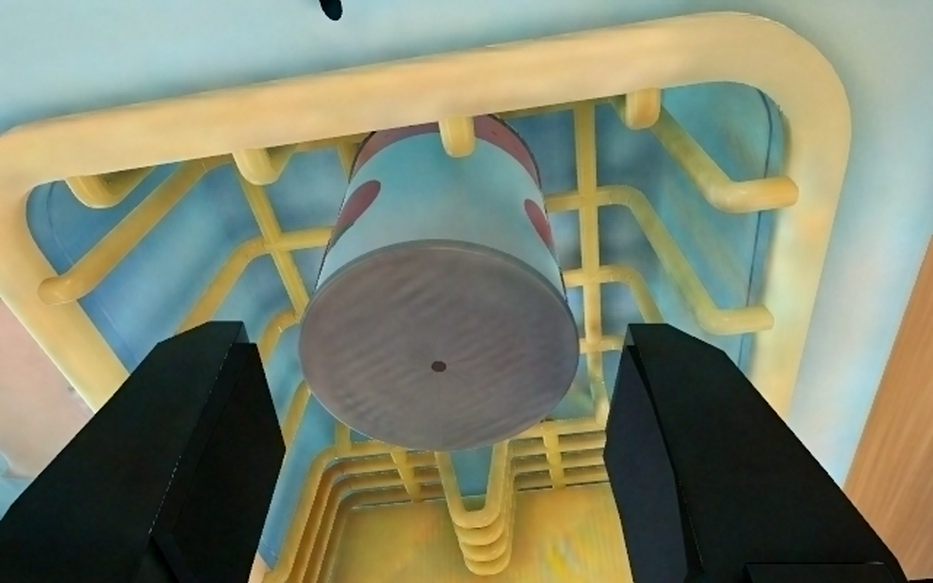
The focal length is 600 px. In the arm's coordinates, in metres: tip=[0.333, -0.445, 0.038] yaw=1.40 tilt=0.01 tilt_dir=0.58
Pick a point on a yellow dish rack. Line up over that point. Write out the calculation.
Yellow dish rack: pixel (637, 64)
Where the gripper would land: (445, 365)
Offset right in the image ≈ 0.025 m
Offset up in the image ≈ 0.045 m
Image right, in the arm's axes = (cos(yaw), sin(yaw)) = (cos(1.40), sin(1.40)) = (0.170, 0.985)
Image up, in the arm's axes = (-sin(yaw), cos(yaw)) = (-0.985, 0.170)
Move = offset right × image right + offset up × image up = 0.025 × (0.170, 0.985) + 0.045 × (-0.985, 0.170) = (-0.040, 0.032) m
Goal = tip + move = (0.333, -0.445) + (-0.040, 0.032) = (0.293, -0.413) m
Distance to move = √((-0.040)² + 0.032²) = 0.051 m
Lined up before moving (within 0.02 m)? 0.051 ≥ 0.02, so no
